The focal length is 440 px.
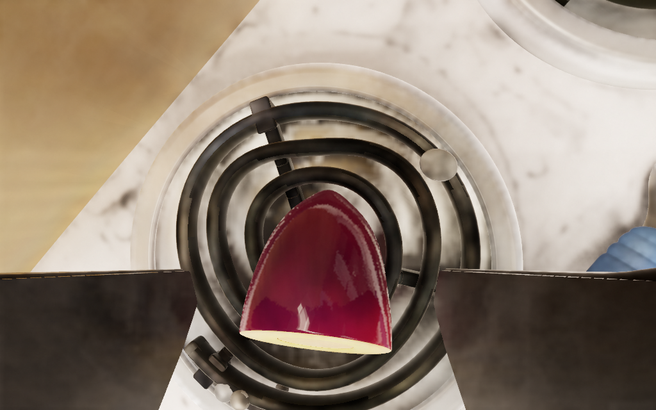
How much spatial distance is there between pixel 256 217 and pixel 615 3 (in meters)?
0.127

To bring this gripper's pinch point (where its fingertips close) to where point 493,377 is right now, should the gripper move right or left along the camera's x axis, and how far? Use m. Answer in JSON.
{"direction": "right", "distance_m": 0.032}

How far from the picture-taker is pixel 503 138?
0.147 m

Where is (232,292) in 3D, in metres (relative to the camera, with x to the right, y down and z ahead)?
(-0.030, 0.028, 0.140)

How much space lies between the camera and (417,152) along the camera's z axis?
0.136 m

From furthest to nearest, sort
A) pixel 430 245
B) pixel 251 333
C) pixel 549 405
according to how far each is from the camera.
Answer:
pixel 430 245
pixel 251 333
pixel 549 405

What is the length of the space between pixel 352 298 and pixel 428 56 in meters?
0.091

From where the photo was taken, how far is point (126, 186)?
0.164m

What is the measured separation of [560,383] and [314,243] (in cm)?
6.3

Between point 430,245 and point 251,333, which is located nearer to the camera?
point 251,333

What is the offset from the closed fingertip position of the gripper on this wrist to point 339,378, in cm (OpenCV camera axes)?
(0.7, 3.3, 2.5)

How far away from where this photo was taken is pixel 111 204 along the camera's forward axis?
0.541 feet

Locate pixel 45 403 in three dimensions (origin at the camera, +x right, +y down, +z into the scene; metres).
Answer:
(-0.036, 0.025, 0.056)

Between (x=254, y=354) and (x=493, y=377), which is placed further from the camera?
(x=254, y=354)

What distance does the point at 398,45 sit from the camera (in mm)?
151

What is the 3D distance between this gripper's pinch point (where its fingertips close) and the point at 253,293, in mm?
16

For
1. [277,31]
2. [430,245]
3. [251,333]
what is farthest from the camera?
[277,31]

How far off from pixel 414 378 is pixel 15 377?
0.352 ft

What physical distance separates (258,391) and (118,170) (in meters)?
0.094

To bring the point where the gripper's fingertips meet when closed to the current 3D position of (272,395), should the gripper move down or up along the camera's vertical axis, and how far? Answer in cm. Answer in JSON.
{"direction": "down", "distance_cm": 4.0}

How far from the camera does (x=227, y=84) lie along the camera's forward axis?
159 millimetres

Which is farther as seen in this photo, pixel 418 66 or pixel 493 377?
pixel 418 66

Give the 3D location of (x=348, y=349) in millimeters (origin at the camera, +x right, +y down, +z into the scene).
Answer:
(6, 40, 121)

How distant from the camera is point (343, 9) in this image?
15.4 centimetres

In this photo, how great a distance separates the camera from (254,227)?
13.9 cm

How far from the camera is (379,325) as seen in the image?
0.106 metres

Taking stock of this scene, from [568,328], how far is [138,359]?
0.070 metres
